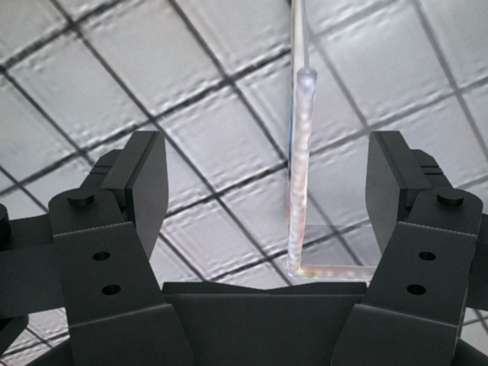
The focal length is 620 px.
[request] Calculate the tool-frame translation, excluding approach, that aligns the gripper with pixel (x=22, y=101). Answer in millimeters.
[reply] left by 102 mm, down by 14 mm
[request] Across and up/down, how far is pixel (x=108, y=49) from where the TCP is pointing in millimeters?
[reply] left by 62 mm, up by 10 mm
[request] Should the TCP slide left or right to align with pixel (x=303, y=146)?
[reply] right
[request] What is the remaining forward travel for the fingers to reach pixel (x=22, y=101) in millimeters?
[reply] 103 mm
